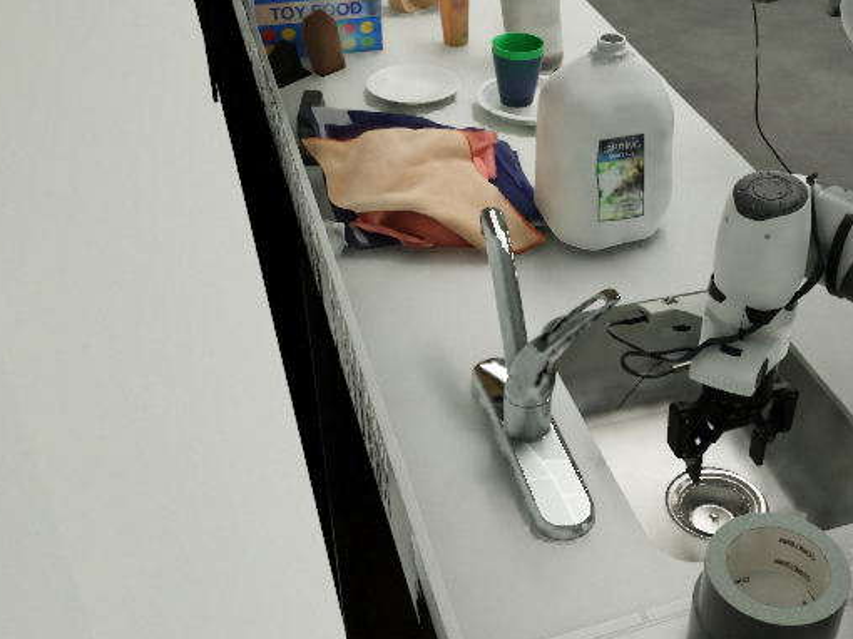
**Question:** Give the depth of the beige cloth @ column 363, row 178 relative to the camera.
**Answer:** 1.35 meters

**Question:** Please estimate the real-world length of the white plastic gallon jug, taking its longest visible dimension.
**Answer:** 0.26 meters

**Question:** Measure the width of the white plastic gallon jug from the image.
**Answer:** 0.17 meters

